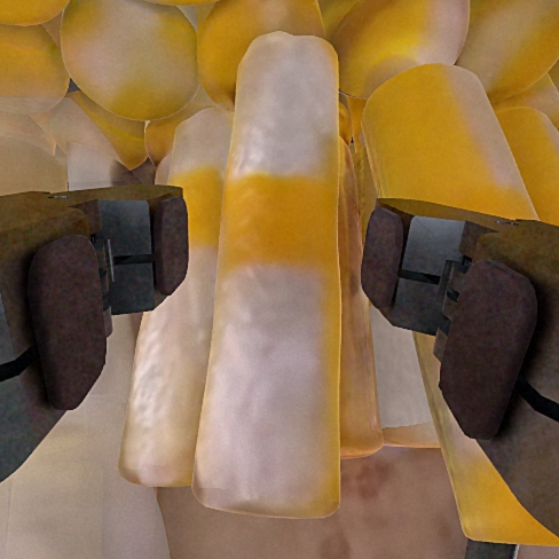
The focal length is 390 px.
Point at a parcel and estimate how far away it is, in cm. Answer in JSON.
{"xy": [270, 349], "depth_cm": 15.9}
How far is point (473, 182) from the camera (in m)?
0.176
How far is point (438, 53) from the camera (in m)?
0.247
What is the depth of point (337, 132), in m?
0.206
